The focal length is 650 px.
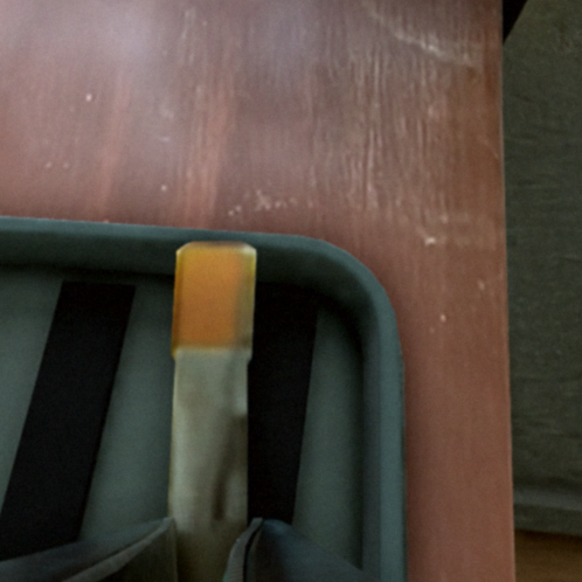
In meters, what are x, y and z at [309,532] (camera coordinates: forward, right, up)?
(0.100, 0.003, -0.037)

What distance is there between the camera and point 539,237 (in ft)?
1.018

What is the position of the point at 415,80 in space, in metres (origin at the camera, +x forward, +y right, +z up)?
(0.137, 0.026, 0.044)

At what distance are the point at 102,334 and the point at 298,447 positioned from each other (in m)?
0.037

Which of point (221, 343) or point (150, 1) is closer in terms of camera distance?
point (221, 343)

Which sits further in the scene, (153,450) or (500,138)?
(500,138)

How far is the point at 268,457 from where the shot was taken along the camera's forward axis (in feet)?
0.333

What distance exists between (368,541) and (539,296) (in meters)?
0.231

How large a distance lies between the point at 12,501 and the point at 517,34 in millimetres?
344

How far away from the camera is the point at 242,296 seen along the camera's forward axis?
0.080 meters

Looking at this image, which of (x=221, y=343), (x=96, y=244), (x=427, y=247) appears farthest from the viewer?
(x=427, y=247)

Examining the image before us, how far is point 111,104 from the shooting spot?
0.130 m

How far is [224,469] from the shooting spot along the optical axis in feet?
0.234

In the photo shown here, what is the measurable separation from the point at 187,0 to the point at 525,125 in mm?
237

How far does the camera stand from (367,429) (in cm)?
10.2

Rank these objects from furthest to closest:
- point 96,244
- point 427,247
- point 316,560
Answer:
point 427,247 > point 96,244 > point 316,560

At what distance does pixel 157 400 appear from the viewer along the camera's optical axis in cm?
10.5

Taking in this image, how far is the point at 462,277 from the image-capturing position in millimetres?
122

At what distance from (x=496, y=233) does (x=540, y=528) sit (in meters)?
0.172

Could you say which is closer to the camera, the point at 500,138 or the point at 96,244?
the point at 96,244

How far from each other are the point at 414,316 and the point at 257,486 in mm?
42

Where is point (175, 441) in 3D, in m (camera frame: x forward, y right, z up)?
(0.073, -0.013, -0.017)

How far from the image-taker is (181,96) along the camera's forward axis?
0.132 metres
